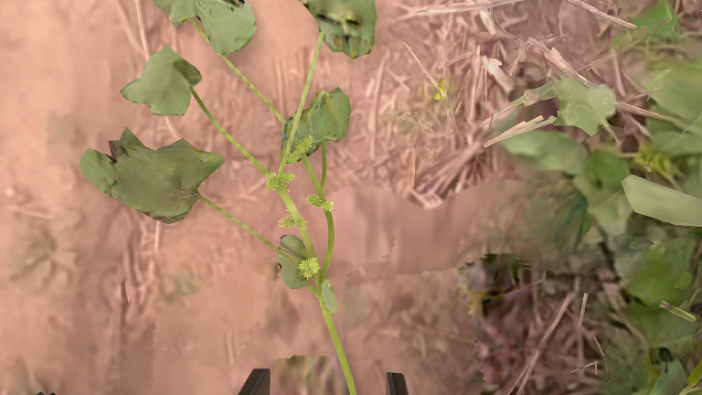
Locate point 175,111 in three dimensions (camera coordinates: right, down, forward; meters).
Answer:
(-0.156, -0.076, 0.317)

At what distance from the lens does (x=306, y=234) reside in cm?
31.4

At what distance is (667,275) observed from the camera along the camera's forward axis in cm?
35.6

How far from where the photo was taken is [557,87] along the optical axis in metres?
0.337

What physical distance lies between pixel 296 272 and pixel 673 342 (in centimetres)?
39.1

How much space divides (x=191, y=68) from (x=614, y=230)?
1.463ft

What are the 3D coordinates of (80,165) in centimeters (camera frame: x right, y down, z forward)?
(-25.6, -3.1, 33.9)

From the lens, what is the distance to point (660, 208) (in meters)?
0.292

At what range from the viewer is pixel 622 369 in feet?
1.159

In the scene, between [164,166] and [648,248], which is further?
[648,248]

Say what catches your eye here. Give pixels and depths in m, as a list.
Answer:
- green branch [299, 258]: 0.340 m
- fallen green leaf [589, 114]: 0.342 m
- green plant sprig [319, 202]: 0.307 m

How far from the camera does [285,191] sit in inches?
11.79

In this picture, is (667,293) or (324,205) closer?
(324,205)

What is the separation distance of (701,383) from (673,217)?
229mm

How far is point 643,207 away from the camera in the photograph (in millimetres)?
296

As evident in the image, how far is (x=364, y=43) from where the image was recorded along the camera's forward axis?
29.2 centimetres

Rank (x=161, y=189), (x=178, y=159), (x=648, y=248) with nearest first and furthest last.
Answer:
(x=178, y=159) < (x=161, y=189) < (x=648, y=248)

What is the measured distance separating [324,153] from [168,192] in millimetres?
145
